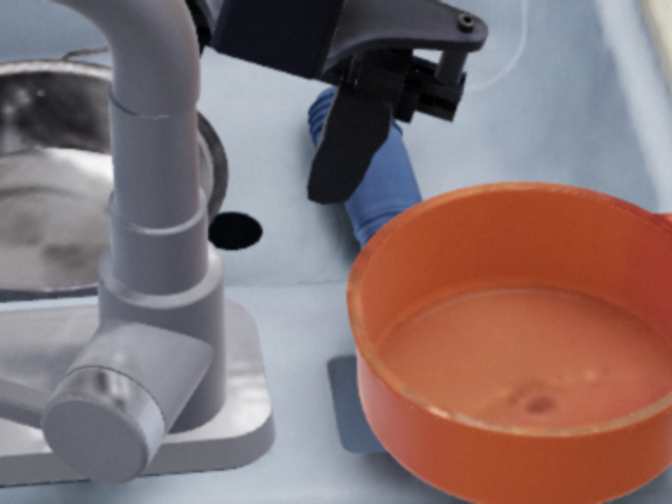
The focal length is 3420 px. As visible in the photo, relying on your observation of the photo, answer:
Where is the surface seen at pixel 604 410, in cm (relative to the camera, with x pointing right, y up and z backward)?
(6.4, -3.8, -81.7)

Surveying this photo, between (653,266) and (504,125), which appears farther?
(504,125)

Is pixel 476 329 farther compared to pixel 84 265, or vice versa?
pixel 84 265

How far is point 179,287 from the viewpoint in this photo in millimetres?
773

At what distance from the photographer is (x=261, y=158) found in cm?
97.8

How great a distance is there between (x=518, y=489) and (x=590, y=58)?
0.197 meters

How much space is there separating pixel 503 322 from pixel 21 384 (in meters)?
0.120

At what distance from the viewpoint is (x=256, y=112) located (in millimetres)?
994

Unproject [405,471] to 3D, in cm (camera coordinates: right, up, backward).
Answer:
(1.6, -5.1, -80.2)

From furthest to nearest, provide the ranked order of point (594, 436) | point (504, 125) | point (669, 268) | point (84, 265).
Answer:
point (504, 125)
point (84, 265)
point (669, 268)
point (594, 436)

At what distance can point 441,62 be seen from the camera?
0.871 m

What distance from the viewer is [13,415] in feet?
2.527

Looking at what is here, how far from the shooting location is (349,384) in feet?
2.752

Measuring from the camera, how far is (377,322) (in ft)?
2.710

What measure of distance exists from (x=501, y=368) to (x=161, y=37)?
14.6 centimetres

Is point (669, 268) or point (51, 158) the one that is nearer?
point (669, 268)

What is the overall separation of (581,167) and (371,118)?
9.6 centimetres

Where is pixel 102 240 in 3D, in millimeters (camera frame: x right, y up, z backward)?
(-64, 3, -933)

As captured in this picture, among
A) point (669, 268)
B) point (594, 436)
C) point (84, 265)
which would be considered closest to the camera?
point (594, 436)

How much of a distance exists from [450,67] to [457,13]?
0.046 ft

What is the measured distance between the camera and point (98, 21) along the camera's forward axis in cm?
72.3

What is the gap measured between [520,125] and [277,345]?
0.177 meters

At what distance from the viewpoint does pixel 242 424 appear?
79.9cm
